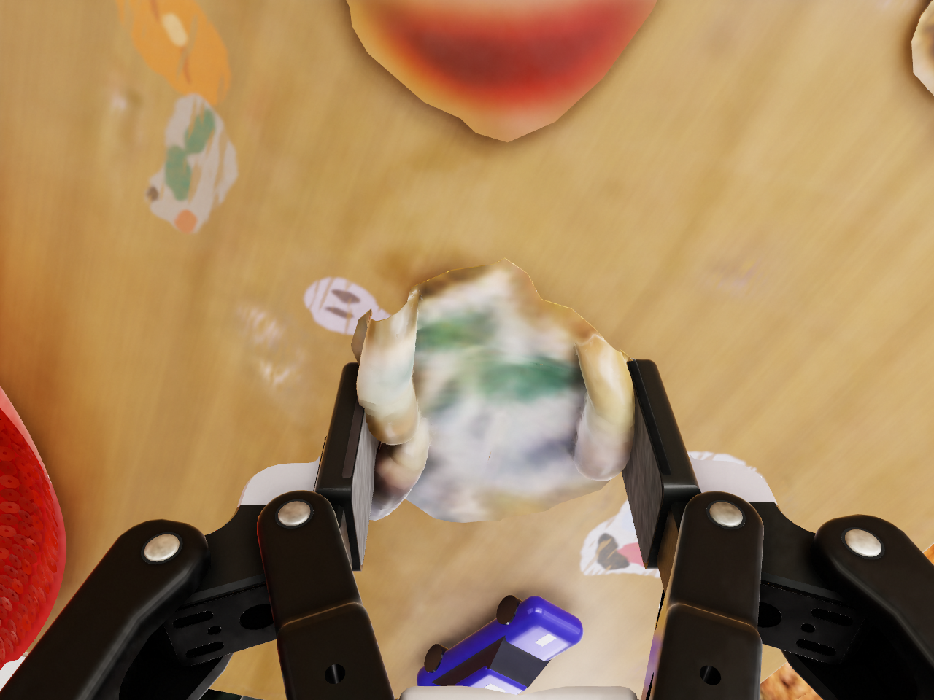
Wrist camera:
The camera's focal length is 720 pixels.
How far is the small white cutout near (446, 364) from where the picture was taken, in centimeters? 14.5
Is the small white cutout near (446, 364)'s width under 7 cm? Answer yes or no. Yes
